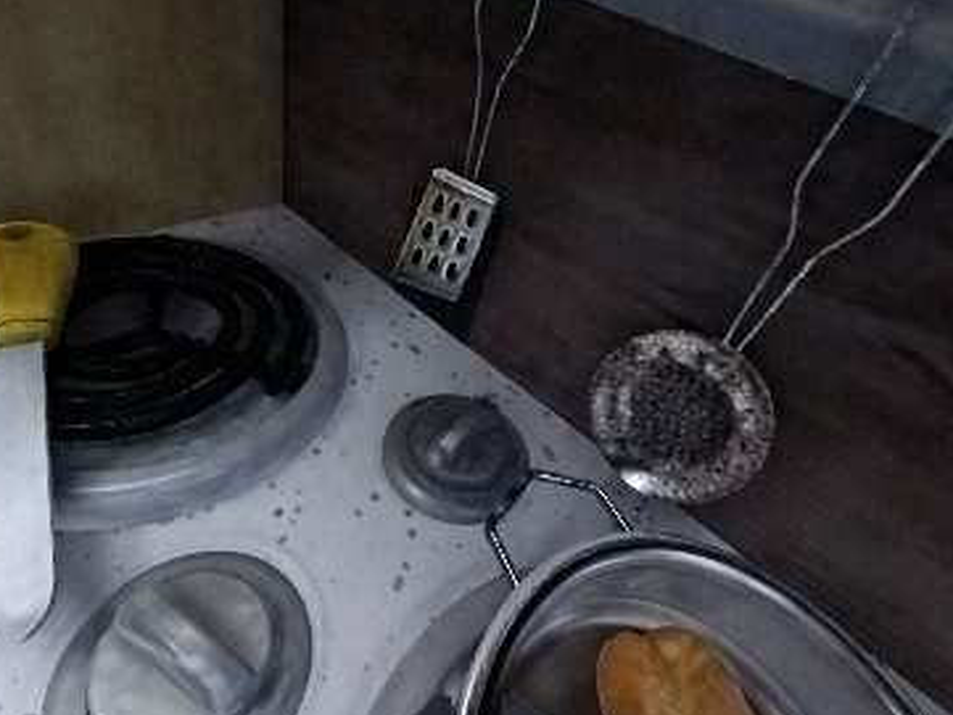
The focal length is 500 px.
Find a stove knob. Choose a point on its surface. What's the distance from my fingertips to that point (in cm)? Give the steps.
Where the fingertips would meet: pixel (473, 713), depth ≈ 9.0 cm
Stove knob: pixel (167, 634), depth ≈ 10.2 cm
Forward = object depth - fingertip depth = 10.2 - 9.0 = 1.2 cm
Right of the fingertips ≈ -6.3 cm
Down from the fingertips ≈ -0.7 cm
Total distance = √(forward² + right² + down²) = √(1.2² + (-6.3)² + (-0.7)²) = 6.5 cm
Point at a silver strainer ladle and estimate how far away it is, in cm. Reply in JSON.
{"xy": [703, 473], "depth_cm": 15.1}
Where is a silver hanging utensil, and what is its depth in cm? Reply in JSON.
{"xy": [458, 186], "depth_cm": 17.7}
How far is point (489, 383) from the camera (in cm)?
21.2
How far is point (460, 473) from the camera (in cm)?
16.0
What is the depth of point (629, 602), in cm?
12.7
